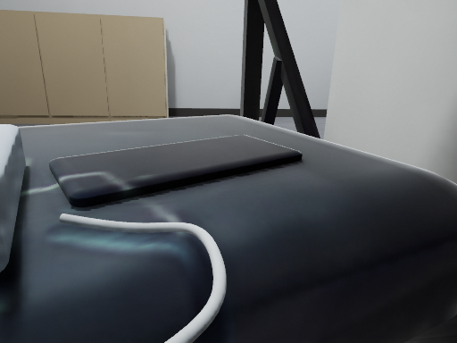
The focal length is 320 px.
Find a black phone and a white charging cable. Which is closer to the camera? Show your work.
Black phone: pixel (212, 155), depth: about 23.0 cm
White charging cable: pixel (212, 303), depth: about 9.0 cm
Compare the depths: 9.0 < 23.0
Answer: white charging cable
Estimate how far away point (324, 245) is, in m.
0.158
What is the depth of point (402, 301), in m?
0.185
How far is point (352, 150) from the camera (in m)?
0.293
